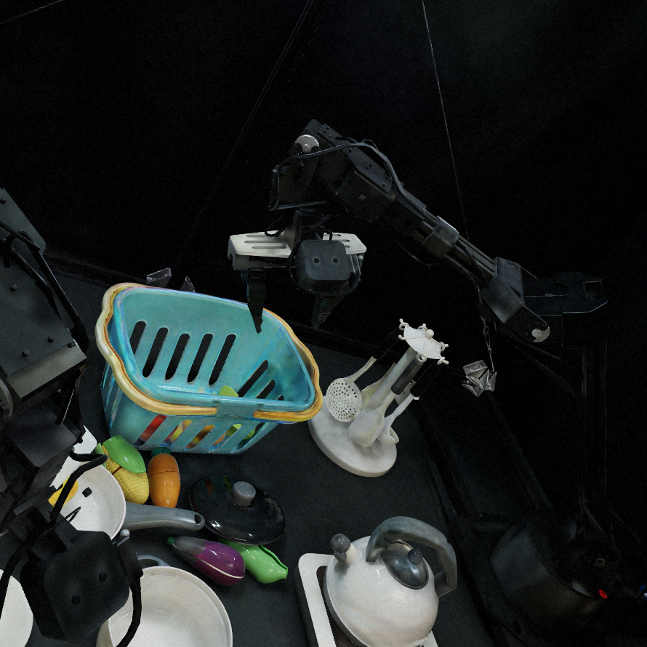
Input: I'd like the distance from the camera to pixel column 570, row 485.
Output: 123.0 centimeters
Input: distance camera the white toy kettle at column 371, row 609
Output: 77.4 centimeters
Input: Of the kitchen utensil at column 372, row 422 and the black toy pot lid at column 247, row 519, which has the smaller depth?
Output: the black toy pot lid
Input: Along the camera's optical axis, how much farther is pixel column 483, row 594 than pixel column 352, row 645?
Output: 15.7 centimeters
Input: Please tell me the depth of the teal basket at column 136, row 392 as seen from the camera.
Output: 76.1 centimeters
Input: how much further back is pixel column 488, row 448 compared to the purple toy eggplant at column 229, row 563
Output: 48.0 centimeters
